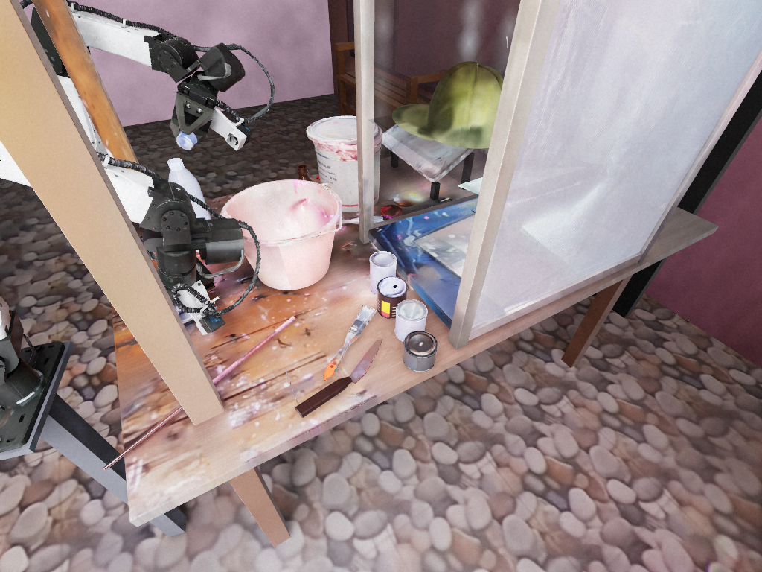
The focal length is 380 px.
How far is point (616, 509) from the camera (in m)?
1.156
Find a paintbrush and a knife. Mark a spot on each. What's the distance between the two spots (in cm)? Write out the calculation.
Paintbrush: at (353, 331), depth ≈ 72.5 cm
Knife: at (359, 369), depth ≈ 66.9 cm
Difference in the image plane ≈ 6.2 cm
Depth difference = 72.5 - 66.9 = 5.6 cm
Straight-line distance = √(difference in the image plane² + depth difference²) = √(6.2² + 5.6²) = 8.4 cm
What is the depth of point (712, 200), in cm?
149.7
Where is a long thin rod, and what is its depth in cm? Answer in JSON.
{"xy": [239, 361], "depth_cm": 67.5}
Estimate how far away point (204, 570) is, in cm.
103.4
